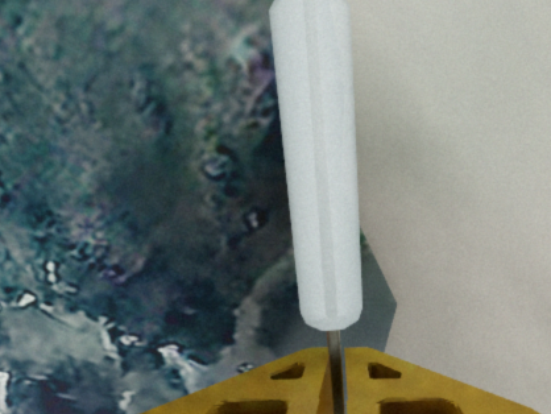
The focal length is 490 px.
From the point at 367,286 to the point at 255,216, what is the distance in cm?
3.6

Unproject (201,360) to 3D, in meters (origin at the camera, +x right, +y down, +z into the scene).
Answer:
(-0.022, 0.047, 0.154)

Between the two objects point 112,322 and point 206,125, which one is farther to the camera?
point 112,322

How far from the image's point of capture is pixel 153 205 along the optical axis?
0.129 m

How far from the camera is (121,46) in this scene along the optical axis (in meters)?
0.111

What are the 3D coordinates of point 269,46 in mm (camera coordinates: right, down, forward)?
(-1, -34, 105)

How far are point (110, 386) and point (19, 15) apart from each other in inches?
4.41

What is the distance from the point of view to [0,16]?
112mm

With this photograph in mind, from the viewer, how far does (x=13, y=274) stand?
0.482 feet

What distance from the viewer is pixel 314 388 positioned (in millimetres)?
73

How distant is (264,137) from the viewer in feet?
0.379

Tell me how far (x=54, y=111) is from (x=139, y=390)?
0.303 feet

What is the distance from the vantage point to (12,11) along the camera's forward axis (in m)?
0.111

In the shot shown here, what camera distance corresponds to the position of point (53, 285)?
14.7cm

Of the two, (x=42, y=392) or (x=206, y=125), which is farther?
(x=42, y=392)

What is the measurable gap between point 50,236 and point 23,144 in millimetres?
26

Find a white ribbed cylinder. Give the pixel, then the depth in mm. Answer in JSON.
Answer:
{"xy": [326, 202], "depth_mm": 66}

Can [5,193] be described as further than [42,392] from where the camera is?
No
